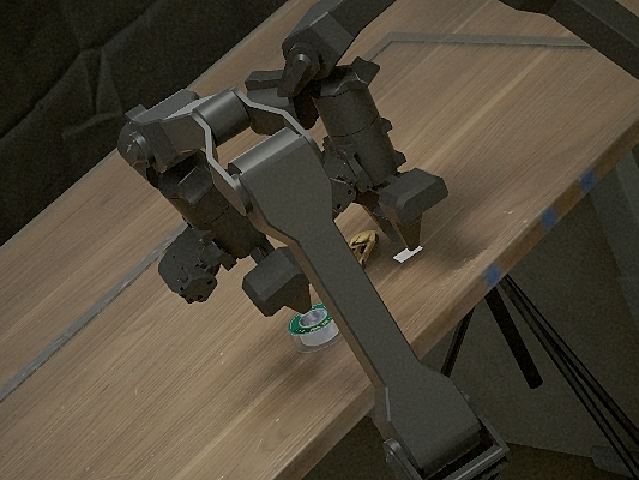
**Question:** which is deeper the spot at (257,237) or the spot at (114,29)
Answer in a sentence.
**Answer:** The spot at (114,29) is more distant.

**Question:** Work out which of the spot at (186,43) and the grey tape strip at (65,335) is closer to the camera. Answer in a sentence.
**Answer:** The grey tape strip at (65,335) is in front.

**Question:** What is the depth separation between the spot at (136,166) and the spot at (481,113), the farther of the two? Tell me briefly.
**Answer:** Around 50 centimetres deeper.

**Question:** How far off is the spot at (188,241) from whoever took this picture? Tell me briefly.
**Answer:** Around 279 centimetres.

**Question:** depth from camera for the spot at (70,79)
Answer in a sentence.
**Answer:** I'd say 355 centimetres.

